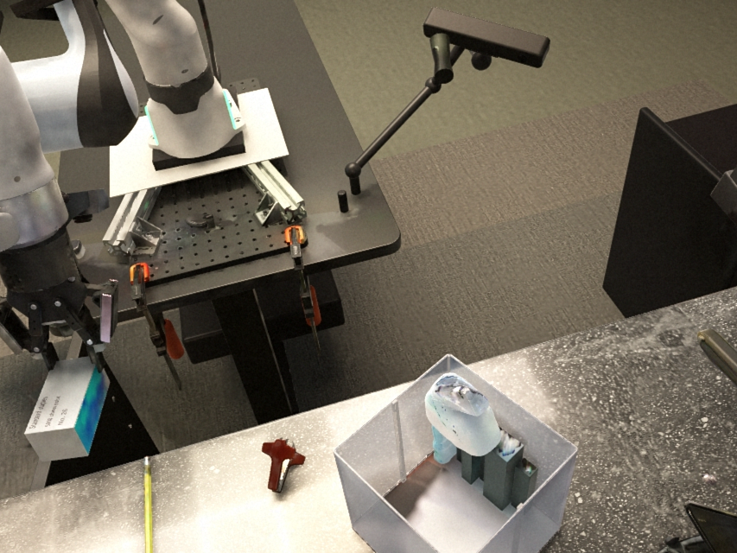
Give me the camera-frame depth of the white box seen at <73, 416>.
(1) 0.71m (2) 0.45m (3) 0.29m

1

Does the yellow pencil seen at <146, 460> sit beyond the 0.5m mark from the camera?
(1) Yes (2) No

1

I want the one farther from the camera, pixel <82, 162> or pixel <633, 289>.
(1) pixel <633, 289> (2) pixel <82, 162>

1

